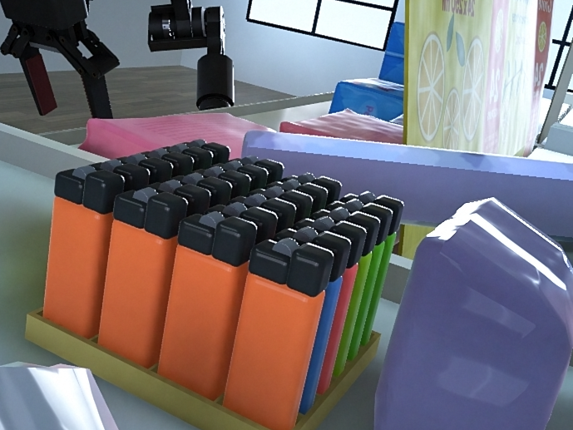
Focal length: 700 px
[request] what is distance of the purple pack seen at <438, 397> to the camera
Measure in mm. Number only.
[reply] 178
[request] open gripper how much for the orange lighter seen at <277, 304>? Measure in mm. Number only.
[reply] 21
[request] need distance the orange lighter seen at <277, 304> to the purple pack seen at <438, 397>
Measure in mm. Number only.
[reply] 47
